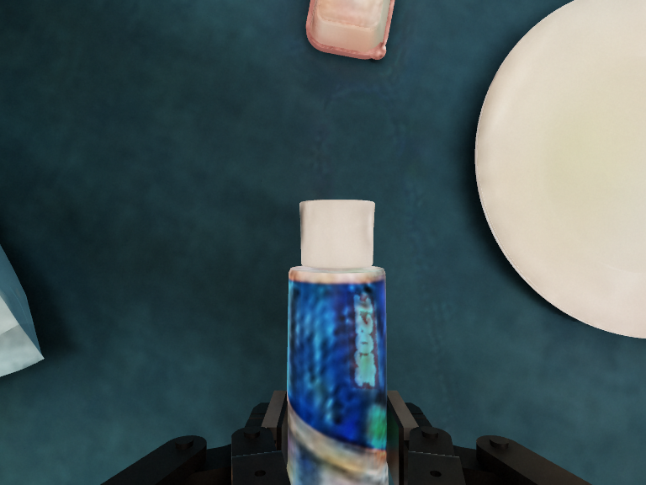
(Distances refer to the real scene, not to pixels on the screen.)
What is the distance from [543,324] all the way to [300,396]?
176 millimetres

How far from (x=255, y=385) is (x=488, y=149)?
0.638 ft

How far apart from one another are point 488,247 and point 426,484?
18.2 cm

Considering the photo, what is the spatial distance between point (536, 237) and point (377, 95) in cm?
12.7

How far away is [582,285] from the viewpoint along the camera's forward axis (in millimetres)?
223

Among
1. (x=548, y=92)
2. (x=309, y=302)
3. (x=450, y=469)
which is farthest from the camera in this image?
(x=548, y=92)

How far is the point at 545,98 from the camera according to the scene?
9.18 inches

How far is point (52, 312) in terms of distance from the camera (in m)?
0.235

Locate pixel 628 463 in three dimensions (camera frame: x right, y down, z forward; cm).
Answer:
(18.4, 13.3, 23.4)

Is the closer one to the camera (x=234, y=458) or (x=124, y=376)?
(x=234, y=458)

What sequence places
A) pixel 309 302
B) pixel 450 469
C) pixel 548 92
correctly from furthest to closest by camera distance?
pixel 548 92
pixel 309 302
pixel 450 469

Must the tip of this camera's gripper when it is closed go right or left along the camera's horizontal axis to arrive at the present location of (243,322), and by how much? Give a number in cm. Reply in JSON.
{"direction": "left", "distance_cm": 5.3}

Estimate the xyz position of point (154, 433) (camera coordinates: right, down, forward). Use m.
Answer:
(-0.102, 0.115, 0.233)

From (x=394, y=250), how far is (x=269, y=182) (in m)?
0.088

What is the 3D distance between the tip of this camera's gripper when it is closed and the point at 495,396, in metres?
0.130

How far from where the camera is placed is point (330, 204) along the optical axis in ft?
0.437

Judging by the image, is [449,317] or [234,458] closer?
[234,458]

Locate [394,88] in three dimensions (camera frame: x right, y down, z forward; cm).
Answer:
(4.4, -9.6, 24.1)

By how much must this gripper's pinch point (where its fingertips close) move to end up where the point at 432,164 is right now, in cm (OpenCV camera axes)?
(6.3, -11.9, 8.7)

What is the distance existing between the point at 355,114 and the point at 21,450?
287mm

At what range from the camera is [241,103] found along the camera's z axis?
24.0 cm

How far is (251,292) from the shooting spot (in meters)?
0.236

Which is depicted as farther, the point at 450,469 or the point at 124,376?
the point at 124,376

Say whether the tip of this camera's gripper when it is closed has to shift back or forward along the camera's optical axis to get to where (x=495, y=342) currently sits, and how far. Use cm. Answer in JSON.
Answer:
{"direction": "forward", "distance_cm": 8.3}

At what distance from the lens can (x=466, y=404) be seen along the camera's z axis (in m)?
0.235

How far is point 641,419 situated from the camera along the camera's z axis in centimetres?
23.5

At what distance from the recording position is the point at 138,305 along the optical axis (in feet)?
0.772
